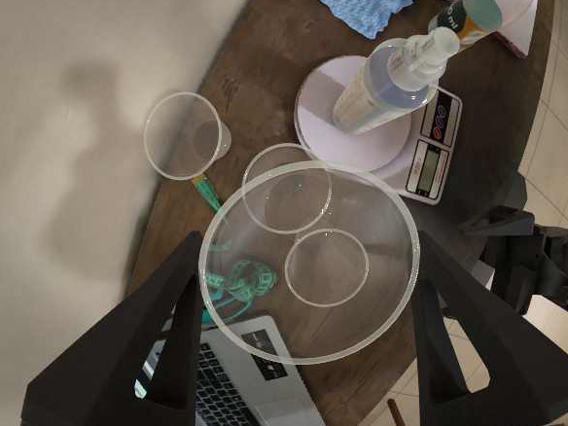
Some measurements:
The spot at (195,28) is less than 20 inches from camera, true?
Yes.
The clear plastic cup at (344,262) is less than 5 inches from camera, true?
No.
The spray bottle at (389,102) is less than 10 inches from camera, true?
Yes.
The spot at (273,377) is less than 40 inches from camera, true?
Yes.
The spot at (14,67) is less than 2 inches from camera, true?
No.
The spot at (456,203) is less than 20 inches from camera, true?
Yes.
